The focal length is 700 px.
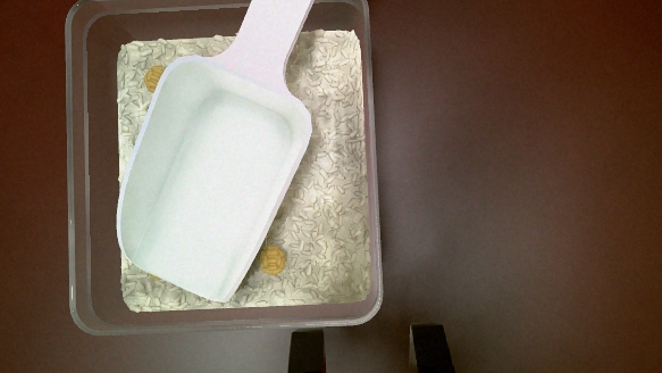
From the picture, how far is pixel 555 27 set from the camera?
13.76 inches

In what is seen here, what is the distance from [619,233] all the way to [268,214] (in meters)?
0.198

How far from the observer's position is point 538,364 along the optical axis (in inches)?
13.27

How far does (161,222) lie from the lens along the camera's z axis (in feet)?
0.828

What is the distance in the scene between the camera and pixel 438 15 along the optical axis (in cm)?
35.2

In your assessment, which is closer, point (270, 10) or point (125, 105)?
point (270, 10)

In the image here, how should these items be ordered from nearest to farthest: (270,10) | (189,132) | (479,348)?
(270,10), (189,132), (479,348)

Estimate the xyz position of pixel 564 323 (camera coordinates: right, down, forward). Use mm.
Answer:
(114, 67, 338)

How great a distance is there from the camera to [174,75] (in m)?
0.225

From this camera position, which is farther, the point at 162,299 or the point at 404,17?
the point at 404,17

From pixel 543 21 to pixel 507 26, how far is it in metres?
0.018

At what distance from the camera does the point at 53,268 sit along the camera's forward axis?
35.0 centimetres

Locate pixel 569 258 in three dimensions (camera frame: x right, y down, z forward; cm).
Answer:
(11.7, 3.5, 34.0)

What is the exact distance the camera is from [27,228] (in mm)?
352

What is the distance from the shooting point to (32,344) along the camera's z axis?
0.347 meters

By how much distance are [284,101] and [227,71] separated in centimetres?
2.0

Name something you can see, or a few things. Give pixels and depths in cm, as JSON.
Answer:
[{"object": "white plastic scoop", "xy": [182, 199], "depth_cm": 25.2}]

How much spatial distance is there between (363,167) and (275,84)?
0.056m
